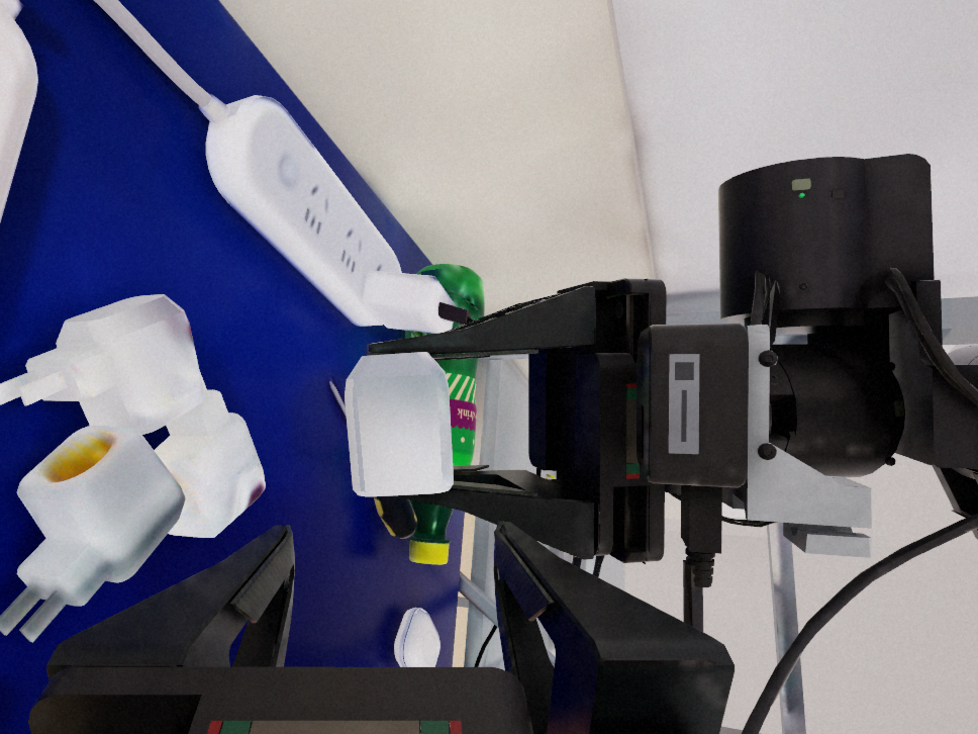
Report the horizontal and vertical correction that brings the gripper in line with the white power strip.
[A] 0.050 meters right, then 0.065 meters up
[B] 0.050 meters right, then 0.065 meters down
[C] 0.050 meters left, then 0.065 meters down
[D] 0.050 meters left, then 0.065 meters up
D
Exercise: find the lateral displacement from the fingertips to the white earbud case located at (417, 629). Use meters.
0.013 meters right
the white plug adapter located at (127, 503) less than 0.2 meters from the end effector fingertips
[A] No
[B] Yes
B
Compute the distance between the fingertips and the white charger plug.
[A] 0.113 meters
[B] 1.148 meters
[C] 0.530 meters
[D] 0.245 meters
D
What is the fingertip distance to point (899, 253)?
[A] 0.399 meters
[B] 0.223 meters
B
From this vantage point, how far off is the white power strip?
[A] 0.363 meters
[B] 0.719 meters
A
How much reach is still needed along the approach axis to get level with the white earbud case?
[A] 0.259 meters
[B] 0.138 meters
[C] 0.039 meters
[D] 0.074 meters
A
